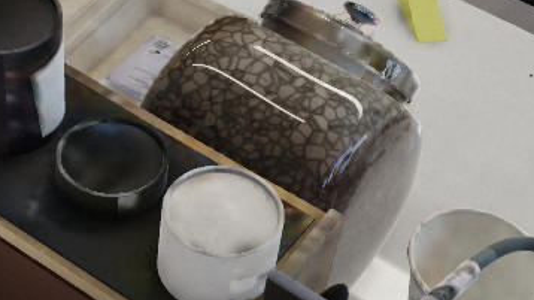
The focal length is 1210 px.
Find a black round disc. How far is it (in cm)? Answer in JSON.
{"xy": [97, 152], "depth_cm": 69.7}
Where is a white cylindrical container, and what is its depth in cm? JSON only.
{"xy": [228, 272], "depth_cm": 61.8}
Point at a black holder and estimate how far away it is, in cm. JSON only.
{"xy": [24, 79], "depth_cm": 67.1}
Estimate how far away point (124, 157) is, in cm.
69.7
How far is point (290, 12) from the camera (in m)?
0.826
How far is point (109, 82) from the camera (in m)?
1.041
